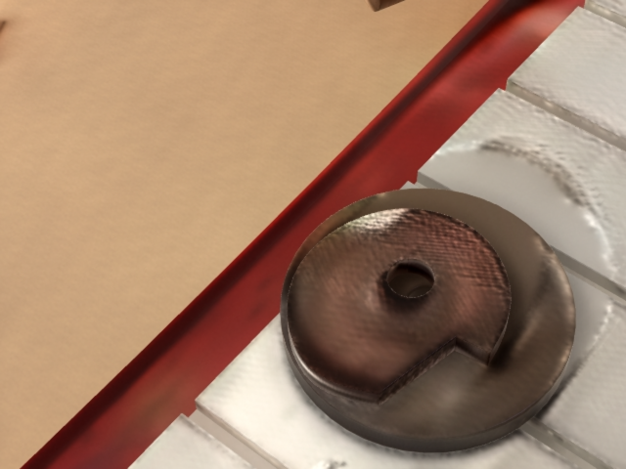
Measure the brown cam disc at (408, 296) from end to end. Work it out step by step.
Real span ≈ 10.9 cm
Endpoints: (289, 341), (501, 262)
Span in the image = √((501 - 289)² + (341 - 262)²) = 226 px
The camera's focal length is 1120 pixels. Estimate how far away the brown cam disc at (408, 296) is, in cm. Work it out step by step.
Depth = focal length × real span / span in the image = 1120 × 10.9 / 226 = 54.0 cm
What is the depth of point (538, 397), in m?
0.503
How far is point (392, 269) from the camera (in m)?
0.537
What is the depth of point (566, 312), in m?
0.530
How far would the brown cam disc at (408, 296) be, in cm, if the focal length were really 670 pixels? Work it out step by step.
Depth = focal length × real span / span in the image = 670 × 10.9 / 226 = 32.3 cm
